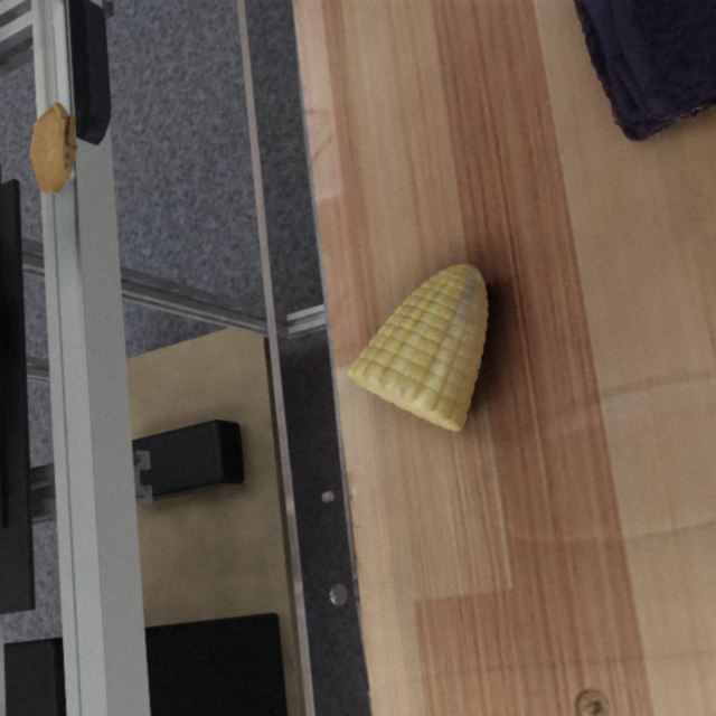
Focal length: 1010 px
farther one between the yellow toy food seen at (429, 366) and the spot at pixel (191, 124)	the spot at pixel (191, 124)
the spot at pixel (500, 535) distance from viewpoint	26.1 cm
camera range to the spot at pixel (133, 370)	105.6 cm
